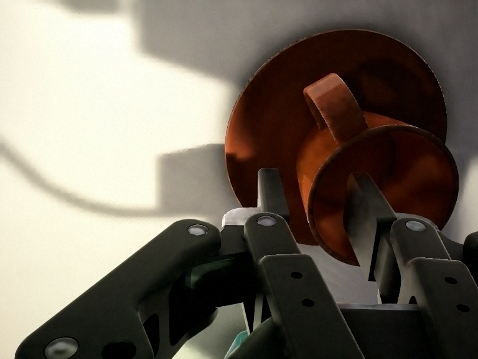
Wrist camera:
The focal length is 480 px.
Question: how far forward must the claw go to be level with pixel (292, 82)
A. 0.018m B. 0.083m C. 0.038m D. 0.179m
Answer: C. 0.038m

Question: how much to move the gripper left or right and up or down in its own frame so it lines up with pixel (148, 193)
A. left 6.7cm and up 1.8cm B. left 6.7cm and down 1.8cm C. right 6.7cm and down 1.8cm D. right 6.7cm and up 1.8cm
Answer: B. left 6.7cm and down 1.8cm

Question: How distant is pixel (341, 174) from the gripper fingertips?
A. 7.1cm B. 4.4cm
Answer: B. 4.4cm

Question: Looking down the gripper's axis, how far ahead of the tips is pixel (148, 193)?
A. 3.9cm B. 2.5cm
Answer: A. 3.9cm

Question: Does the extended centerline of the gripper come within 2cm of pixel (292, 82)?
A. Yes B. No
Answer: B. No

